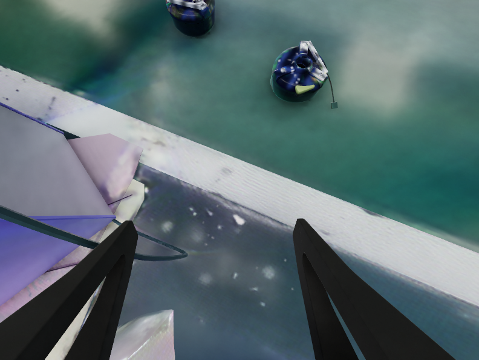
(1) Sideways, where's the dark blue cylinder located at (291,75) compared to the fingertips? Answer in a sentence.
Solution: The arm's lateral step to align the jaws with the dark blue cylinder located at (291,75) is 80 mm right.
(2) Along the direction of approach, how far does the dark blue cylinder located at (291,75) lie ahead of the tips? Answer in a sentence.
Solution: The forward distance from the fingertips along the tool axis to the dark blue cylinder located at (291,75) is 190 mm.
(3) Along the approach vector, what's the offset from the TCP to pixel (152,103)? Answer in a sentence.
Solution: In the pointing direction, the distance still to close between the jaws and pixel (152,103) is 209 mm.
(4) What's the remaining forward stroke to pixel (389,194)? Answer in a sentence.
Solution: Looking down the gripper's axis, the fingertips are behind pixel (389,194) by 107 mm.
